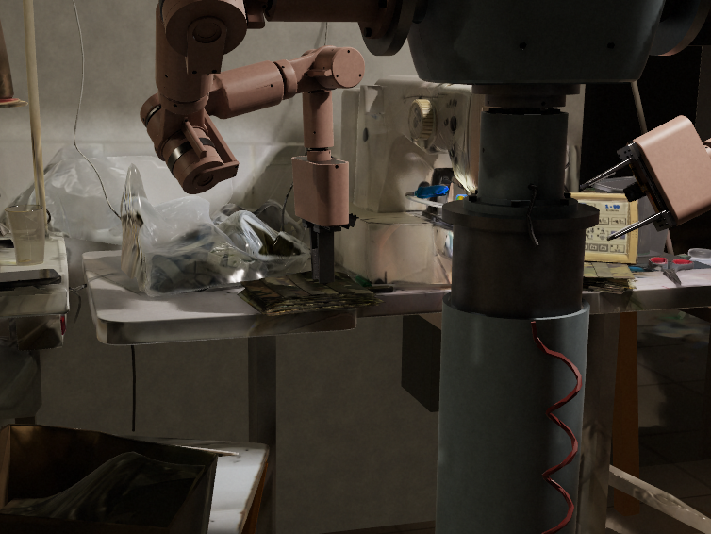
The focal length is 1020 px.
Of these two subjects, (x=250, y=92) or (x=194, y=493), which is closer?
(x=194, y=493)

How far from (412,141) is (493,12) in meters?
0.684

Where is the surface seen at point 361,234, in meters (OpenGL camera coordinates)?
(0.010, 0.057, -1.783)

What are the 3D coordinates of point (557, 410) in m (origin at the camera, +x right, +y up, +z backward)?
(0.237, -0.169, -1.212)

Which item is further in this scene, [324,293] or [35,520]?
[324,293]

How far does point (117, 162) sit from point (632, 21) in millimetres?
1222

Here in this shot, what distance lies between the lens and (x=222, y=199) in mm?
2156

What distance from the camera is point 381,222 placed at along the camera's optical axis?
5.779ft

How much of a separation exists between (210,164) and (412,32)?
332mm

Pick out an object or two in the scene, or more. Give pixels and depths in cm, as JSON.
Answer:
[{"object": "clear drinking cup", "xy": [29, 227], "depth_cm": 169.8}]

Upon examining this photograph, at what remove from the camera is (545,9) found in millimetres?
1099

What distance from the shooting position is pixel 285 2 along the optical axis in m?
1.071

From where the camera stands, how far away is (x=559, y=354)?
3.819ft

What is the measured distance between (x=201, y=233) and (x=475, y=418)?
0.804 meters

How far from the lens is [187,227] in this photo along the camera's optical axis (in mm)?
1889

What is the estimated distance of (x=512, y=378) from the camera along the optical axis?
46.97 inches

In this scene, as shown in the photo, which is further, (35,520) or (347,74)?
(347,74)

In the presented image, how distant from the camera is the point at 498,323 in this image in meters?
1.185
